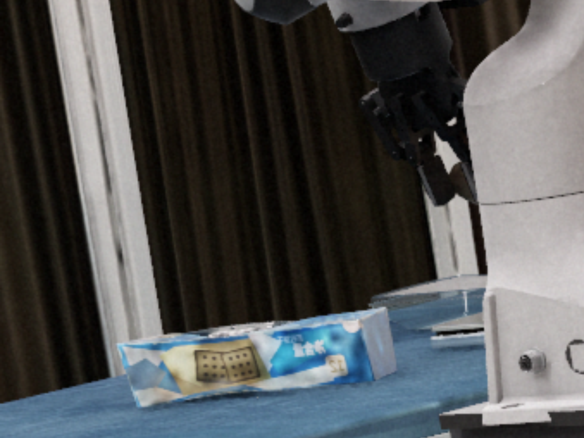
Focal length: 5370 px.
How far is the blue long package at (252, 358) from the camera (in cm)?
412.8
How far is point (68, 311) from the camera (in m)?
4.37
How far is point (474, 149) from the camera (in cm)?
355.1
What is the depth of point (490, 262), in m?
3.56
